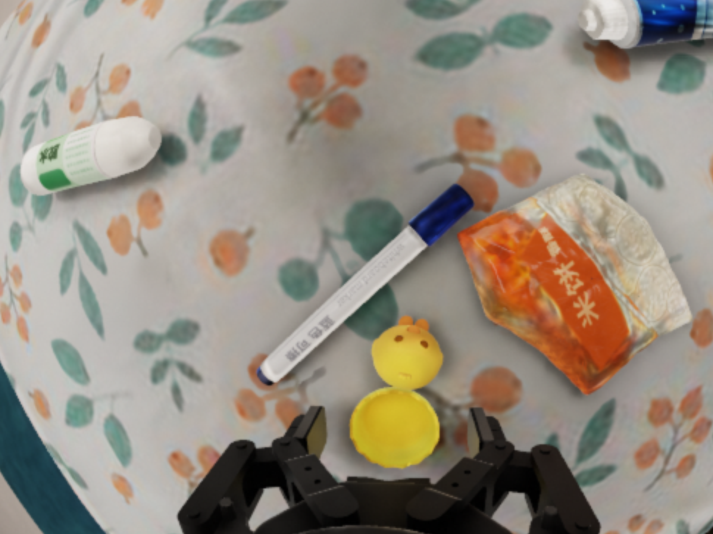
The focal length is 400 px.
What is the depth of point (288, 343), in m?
0.202
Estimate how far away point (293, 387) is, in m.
0.218
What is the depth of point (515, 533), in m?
0.232
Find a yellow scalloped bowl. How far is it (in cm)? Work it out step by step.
Pixel: (399, 428)
Edges: (350, 428), (439, 428)
Size in the image = 439 - 350 = 89 px
Physical size: about 4.8 cm
Distance from the camera = focal length * physical size / size in the image = 400 * 4.8 / 89 = 21.6 cm
